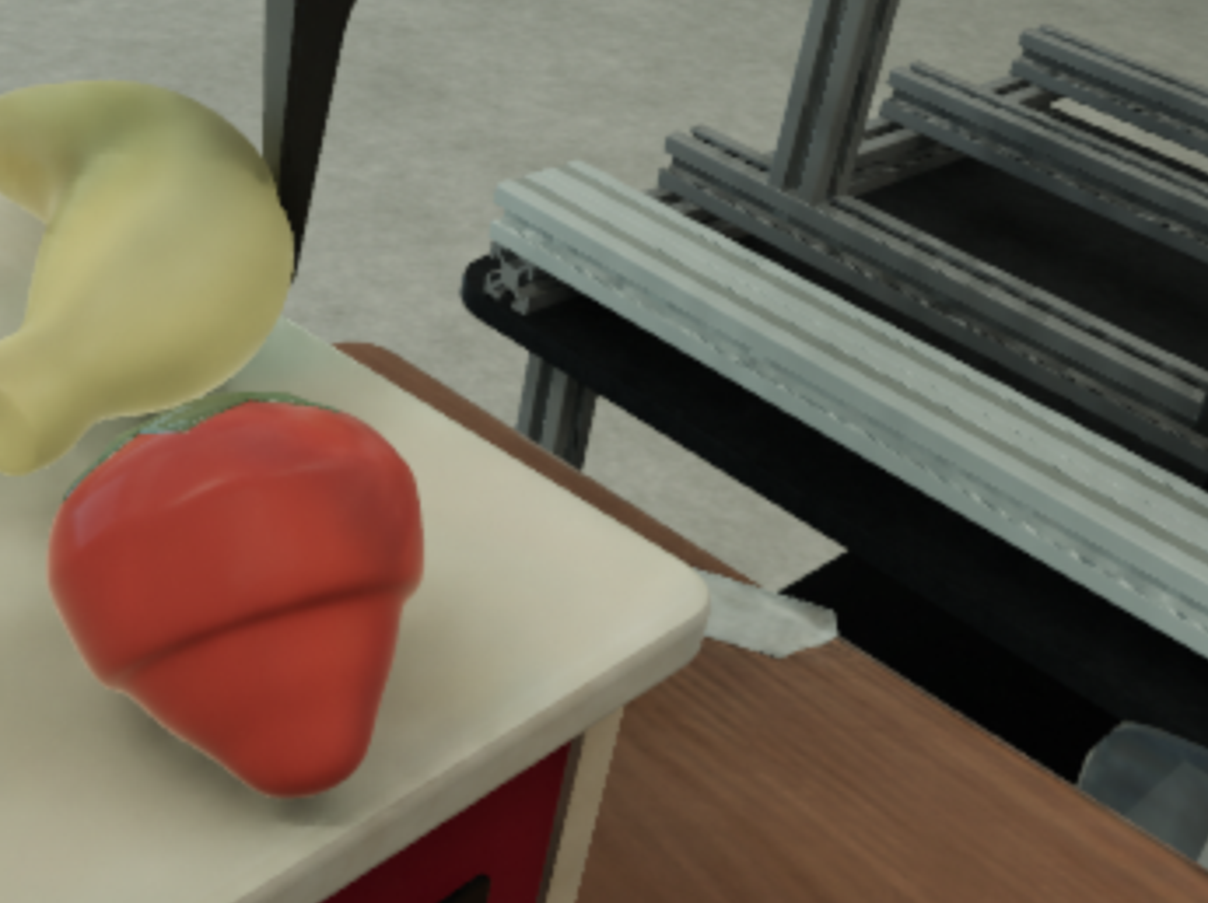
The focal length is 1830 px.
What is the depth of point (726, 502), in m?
1.66
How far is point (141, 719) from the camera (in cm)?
20.8
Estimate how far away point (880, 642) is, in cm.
72.5
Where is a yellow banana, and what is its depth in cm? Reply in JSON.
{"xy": [138, 323], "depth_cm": 22.4}
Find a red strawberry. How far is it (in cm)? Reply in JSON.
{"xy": [229, 568], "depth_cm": 18.2}
